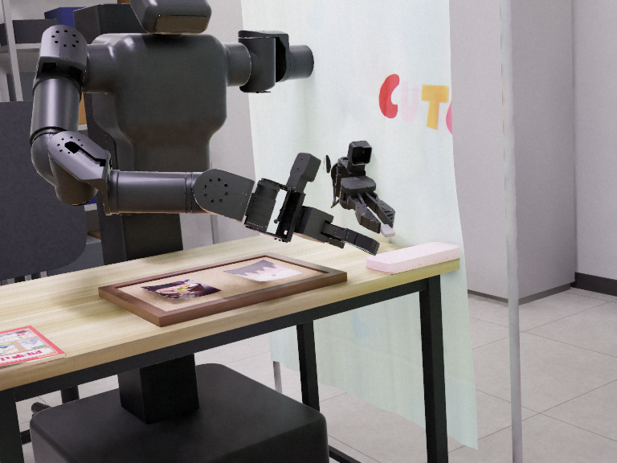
Please report the distance between the lens and the red picture book @ column 6, row 354. (Unit: m) Leave out the unit.
Answer:
1.32
Which is nearest the camera out of the brown framed cork board @ column 120, row 297 and point column 173, row 399?
Answer:
brown framed cork board @ column 120, row 297
Would point column 577, row 385 be farther from the viewpoint than point column 168, row 156? Reply YES or NO.
Answer:
YES.
Range to the pink pencil case @ column 380, row 262? (Unit: m) Leave out the unit.
Answer:
1.68
From this vantage point, how far off is point column 415, row 283? (Unit: m) Leave out the unit.
Answer:
1.75
Using depth, how far is the red picture book @ column 6, row 354 from the brown framed cork board @ column 120, row 297? (Unit: m) Leave out the unit.
Answer:
0.29
Estimate depth: point column 164, row 38. (Unit: m) Leave out the unit.
Answer:
1.79
Please tell me the depth of point column 183, row 20 as seen from the camera. (Unit: m) Leave out the unit.
Answer:
1.73
